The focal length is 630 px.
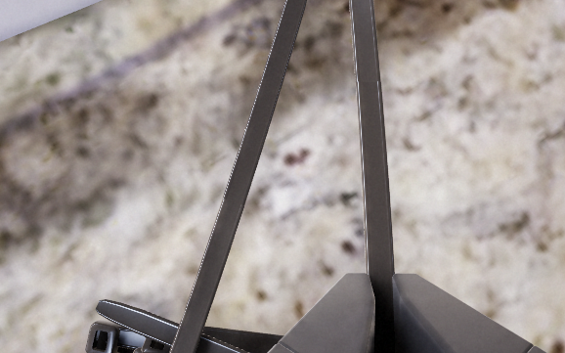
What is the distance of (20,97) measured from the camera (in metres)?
0.15

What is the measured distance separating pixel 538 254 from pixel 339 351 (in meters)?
0.10

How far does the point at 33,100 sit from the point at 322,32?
0.07m

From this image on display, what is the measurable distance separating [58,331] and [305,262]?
0.186 feet

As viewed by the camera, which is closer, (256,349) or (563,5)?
(256,349)

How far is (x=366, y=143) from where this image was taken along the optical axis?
0.374ft

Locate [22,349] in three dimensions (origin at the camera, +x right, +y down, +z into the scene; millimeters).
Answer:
(-56, 37, 135)

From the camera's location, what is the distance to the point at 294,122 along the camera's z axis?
0.15 meters

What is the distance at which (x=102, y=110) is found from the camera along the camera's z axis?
5.94 inches

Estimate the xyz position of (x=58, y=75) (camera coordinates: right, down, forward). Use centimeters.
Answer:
(-5.4, -2.4, 15.2)

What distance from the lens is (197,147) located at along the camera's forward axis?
150mm

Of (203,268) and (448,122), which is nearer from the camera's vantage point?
(203,268)

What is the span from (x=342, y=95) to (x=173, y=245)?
55mm

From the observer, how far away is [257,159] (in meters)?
0.13

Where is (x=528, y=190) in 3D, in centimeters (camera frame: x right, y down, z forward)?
(6.0, 0.3, 15.3)

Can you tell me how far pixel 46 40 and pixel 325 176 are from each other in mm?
76

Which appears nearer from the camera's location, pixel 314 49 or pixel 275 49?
pixel 275 49

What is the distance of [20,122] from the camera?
5.85 inches

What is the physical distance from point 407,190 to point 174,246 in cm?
5.7

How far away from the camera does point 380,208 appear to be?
0.11 metres

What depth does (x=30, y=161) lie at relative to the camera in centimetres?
14.6
